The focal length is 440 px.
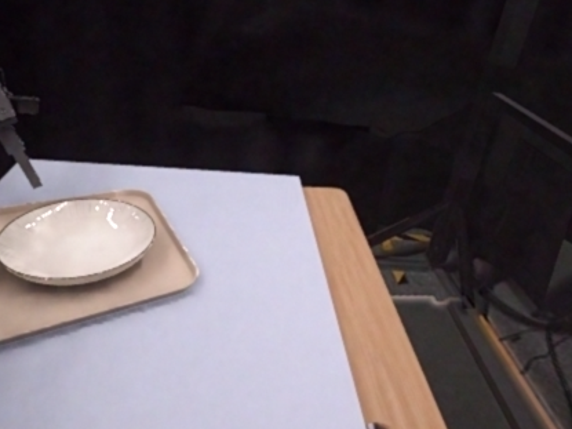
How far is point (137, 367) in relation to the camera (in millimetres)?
471

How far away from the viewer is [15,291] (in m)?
0.55

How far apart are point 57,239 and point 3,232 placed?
58 mm

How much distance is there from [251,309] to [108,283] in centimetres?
17.9

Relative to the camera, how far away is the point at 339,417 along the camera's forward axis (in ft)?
1.43

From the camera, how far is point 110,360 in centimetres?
47.6

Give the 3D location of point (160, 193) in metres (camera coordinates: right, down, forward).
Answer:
(-0.209, -0.036, 0.771)

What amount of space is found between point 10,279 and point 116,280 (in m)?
0.12

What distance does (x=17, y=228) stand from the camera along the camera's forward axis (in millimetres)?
608

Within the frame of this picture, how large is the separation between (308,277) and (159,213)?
0.842 ft

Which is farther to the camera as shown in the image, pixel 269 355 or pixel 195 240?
pixel 195 240

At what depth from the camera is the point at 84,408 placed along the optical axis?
1.407 feet

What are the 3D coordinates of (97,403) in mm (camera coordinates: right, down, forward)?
(-174, 176, 434)

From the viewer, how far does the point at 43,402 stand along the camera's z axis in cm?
43.2

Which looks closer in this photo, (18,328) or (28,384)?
(28,384)

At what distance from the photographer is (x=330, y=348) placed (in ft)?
1.68

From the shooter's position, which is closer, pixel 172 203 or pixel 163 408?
pixel 163 408
